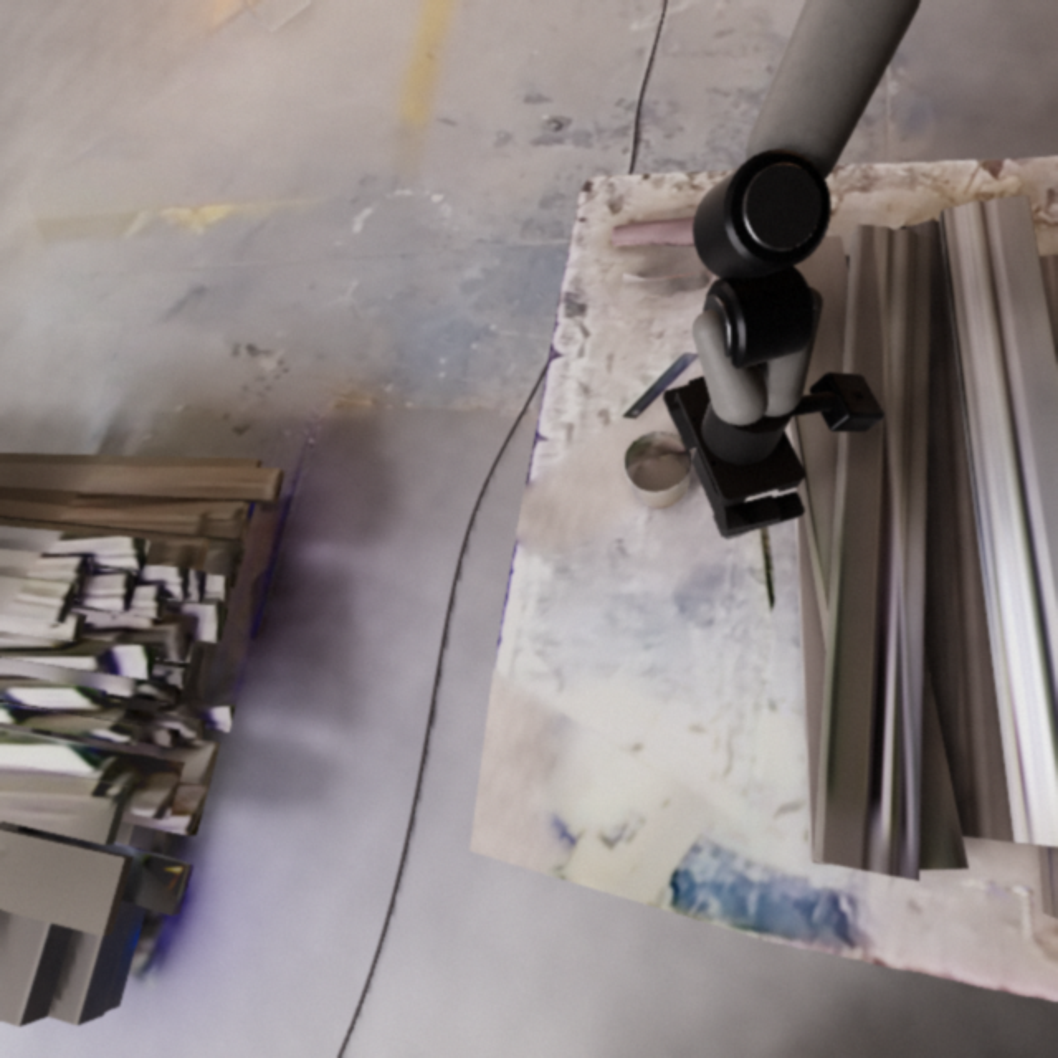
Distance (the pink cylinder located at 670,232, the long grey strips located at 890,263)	23.1 cm
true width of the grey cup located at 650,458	6.7 cm
